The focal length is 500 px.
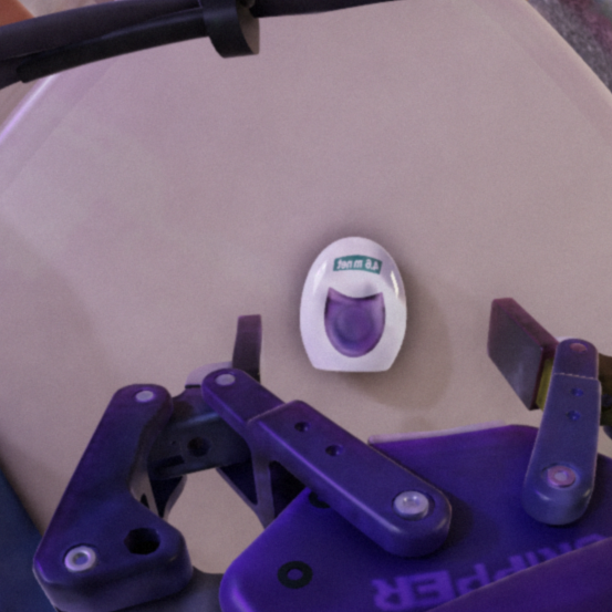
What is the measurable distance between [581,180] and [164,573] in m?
0.22

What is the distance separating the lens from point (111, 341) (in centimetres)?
20.0

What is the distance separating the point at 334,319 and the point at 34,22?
14.5 centimetres

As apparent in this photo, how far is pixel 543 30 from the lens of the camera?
0.624ft

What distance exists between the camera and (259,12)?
0.05 m

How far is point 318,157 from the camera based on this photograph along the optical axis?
194mm

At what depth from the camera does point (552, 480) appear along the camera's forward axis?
0.07 meters

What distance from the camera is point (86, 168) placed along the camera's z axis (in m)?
0.19

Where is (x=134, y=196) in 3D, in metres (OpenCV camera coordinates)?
(-0.070, -0.044, 0.192)

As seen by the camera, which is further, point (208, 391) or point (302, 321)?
point (302, 321)

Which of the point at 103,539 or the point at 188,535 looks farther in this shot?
the point at 188,535

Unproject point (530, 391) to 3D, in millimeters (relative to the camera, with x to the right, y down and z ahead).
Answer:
(64, 25, 132)

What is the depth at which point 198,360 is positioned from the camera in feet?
0.66

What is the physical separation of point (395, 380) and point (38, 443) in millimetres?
165

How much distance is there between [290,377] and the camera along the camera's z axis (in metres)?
0.20

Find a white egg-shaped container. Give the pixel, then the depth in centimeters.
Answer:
[352, 284], 18.0 centimeters

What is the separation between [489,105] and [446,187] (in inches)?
1.69
